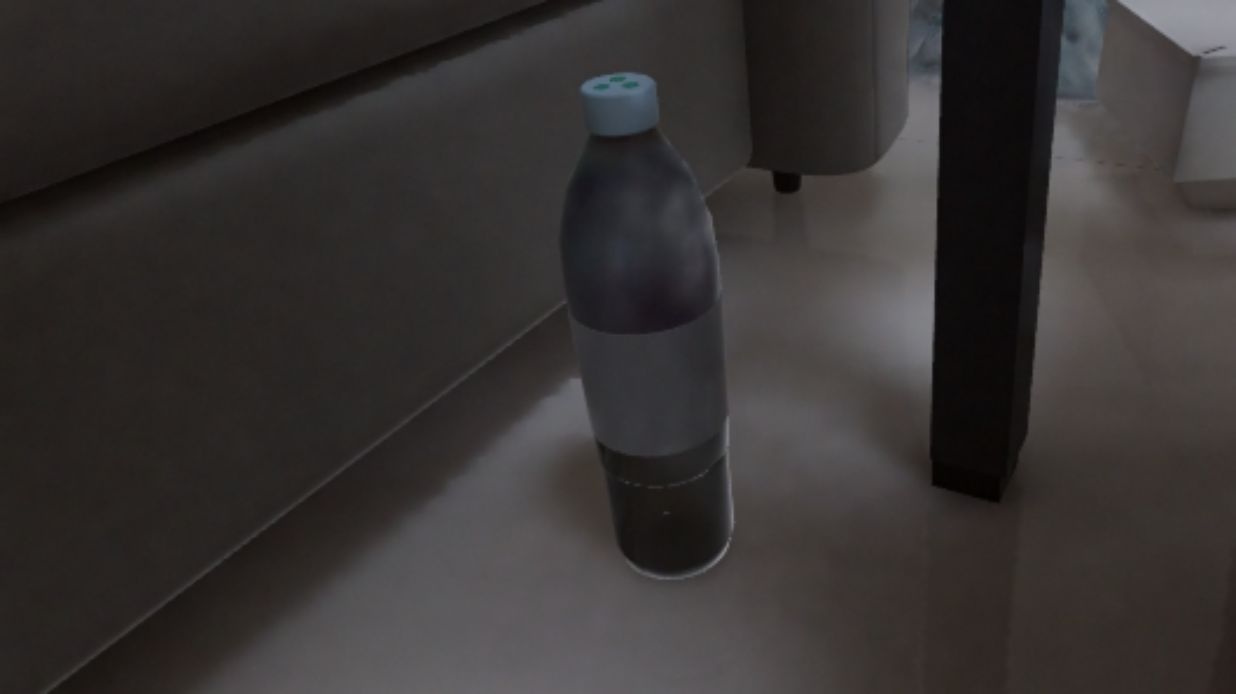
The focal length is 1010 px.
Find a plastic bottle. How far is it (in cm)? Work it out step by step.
Location: (678, 440)
Endpoints: (577, 362), (723, 346)
Size in the image = √((723 - 577)² + (362 - 346)²) = 147 px
Physical size ≈ 6.6 cm
Distance = focal length · physical size / size in the image = 1010 · 6.6 / 147 = 45.3 cm
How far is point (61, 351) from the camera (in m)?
0.34
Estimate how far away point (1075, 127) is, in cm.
102.9
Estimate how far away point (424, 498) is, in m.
0.58
